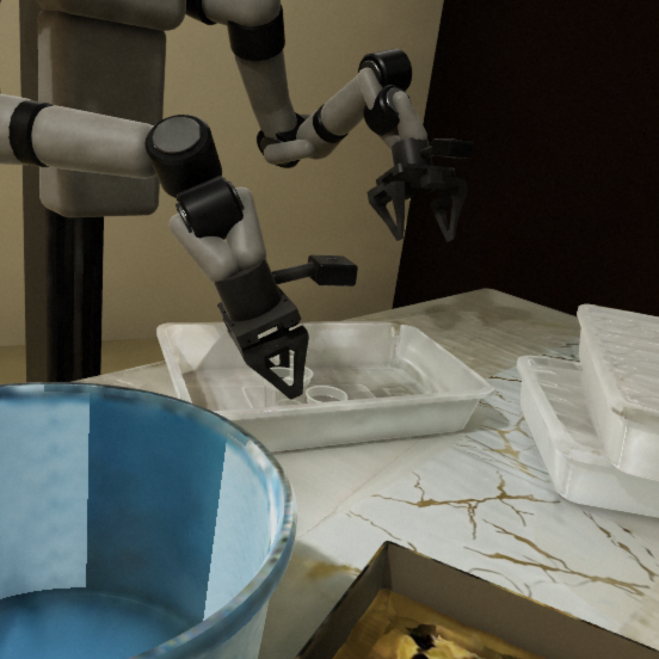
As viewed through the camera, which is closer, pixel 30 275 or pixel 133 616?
pixel 133 616

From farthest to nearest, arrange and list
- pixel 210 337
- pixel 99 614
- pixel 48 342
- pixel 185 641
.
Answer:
pixel 48 342, pixel 210 337, pixel 99 614, pixel 185 641

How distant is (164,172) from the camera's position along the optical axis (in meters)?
0.659

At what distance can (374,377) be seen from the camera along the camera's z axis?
94.7cm

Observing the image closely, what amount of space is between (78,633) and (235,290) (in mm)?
322

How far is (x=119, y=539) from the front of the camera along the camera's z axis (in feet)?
1.564

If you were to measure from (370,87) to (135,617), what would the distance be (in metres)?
0.786

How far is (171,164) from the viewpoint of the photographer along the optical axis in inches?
25.40

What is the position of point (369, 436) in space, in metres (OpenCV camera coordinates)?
(0.044, 0.118, 0.764)

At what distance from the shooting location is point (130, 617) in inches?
18.68

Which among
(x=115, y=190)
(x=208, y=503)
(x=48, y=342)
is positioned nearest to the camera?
(x=208, y=503)

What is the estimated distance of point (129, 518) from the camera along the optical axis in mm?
471

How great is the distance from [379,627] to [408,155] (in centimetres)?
70.1

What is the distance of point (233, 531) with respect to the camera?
42.4cm

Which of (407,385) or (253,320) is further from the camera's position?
(407,385)

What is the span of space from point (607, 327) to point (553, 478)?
0.244 meters

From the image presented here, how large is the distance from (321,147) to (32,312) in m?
0.586

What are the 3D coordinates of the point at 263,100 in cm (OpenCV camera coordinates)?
(-11.1, -38.2, 116.2)

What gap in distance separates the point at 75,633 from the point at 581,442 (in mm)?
495

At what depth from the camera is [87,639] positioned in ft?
1.483

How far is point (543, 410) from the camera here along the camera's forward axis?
75.1cm

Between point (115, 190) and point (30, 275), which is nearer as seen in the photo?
point (115, 190)

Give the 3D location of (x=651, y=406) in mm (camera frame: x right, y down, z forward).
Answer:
(297, 71, 637)
